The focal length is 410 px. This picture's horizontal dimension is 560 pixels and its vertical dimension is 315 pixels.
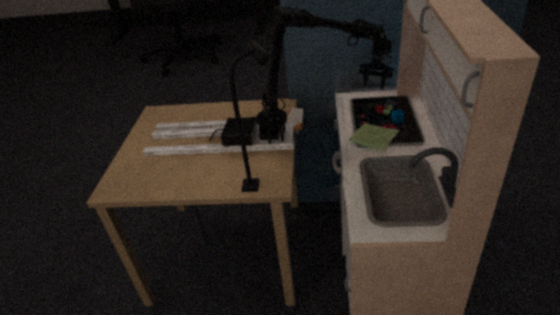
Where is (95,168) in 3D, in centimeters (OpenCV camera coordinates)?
(-95.2, 5.9, 213.8)

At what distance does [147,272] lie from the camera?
1568mm

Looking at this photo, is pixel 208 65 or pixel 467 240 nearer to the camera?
pixel 467 240

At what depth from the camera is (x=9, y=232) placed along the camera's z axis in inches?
71.68

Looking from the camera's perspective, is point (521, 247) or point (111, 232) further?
point (521, 247)

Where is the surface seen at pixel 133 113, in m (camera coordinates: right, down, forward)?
(-0.907, -0.275, 2.571)

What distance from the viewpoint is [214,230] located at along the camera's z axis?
5.609 ft

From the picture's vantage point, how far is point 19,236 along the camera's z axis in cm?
179.3

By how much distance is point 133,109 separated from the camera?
2605mm

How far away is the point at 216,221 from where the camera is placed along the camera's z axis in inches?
68.88

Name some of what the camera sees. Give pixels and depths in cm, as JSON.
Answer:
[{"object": "green cloth", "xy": [365, 139], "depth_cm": 119.7}]

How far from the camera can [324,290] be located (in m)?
1.432

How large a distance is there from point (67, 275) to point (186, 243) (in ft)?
1.517

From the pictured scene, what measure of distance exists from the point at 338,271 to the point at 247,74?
68.06 inches

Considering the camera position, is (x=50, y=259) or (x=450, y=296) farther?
(x=50, y=259)

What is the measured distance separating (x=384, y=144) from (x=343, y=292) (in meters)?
0.562

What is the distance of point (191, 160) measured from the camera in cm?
124.9

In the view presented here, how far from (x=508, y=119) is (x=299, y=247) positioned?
1.040 m
